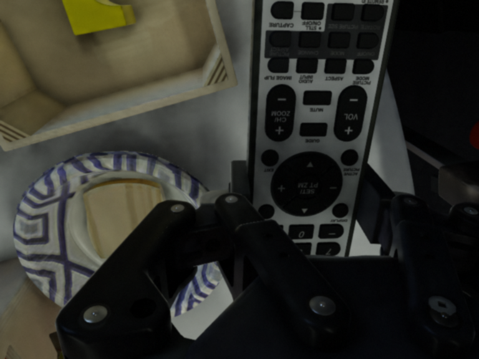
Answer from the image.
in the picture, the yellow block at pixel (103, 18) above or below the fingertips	above
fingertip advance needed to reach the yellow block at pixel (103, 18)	5.8 centimeters
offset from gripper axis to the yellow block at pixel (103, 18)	left: 9.9 centimeters / up: 6.9 centimeters
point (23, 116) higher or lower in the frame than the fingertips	higher
